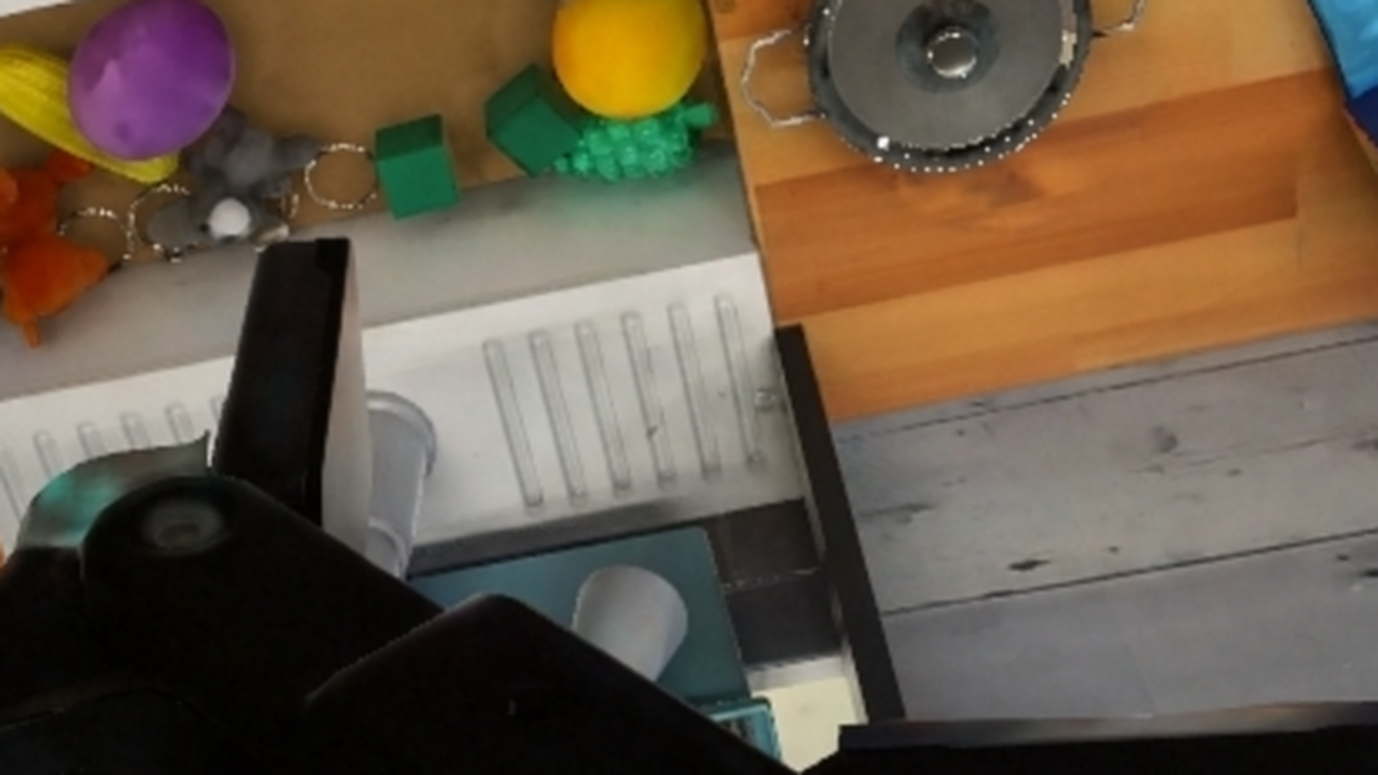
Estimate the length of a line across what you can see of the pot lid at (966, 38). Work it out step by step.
Physical size ≈ 9.9 cm
Endpoints: (804, 38), (1089, 38)
Size in the image = 1089 − 804 = 285 px
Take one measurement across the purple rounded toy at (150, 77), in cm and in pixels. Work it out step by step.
Physical size ≈ 6.4 cm
Endpoints: (67, 77), (233, 77)
Size in the image = 233 − 67 = 166 px
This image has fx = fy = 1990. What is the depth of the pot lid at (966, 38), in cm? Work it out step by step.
Distance = focal length × physical size ÷ size in the image = 1990 × 9.9 ÷ 285 = 69.1 cm
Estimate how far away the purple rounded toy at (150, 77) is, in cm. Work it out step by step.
Distance = focal length × physical size ÷ size in the image = 1990 × 6.4 ÷ 166 = 76.7 cm
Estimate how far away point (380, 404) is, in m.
0.779
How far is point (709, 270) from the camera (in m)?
0.762
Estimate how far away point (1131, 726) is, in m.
0.098
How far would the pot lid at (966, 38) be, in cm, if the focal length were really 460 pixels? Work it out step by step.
Distance = focal length × physical size ÷ size in the image = 460 × 9.9 ÷ 285 = 16.0 cm
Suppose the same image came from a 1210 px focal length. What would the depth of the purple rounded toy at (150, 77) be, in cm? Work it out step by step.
Distance = focal length × physical size ÷ size in the image = 1210 × 6.4 ÷ 166 = 46.7 cm
